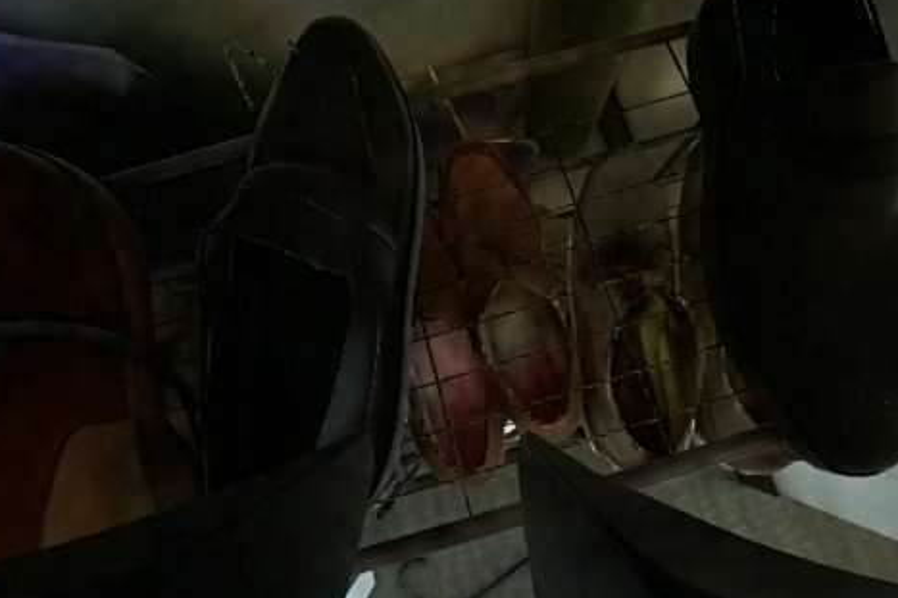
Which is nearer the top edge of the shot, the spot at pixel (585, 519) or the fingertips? the fingertips
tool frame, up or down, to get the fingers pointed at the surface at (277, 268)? down
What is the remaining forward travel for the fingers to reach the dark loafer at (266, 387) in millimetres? 120
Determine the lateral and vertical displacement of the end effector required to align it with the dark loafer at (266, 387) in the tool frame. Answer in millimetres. left 107 / down 108
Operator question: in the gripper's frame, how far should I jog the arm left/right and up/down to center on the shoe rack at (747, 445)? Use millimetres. right 162 / down 142
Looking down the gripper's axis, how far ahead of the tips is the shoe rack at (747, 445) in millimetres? 110
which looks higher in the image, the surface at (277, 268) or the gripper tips the surface at (277, 268)
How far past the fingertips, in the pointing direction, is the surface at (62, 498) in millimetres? 51
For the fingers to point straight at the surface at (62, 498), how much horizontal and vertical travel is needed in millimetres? left 163 / down 99
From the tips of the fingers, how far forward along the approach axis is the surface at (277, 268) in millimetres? 170
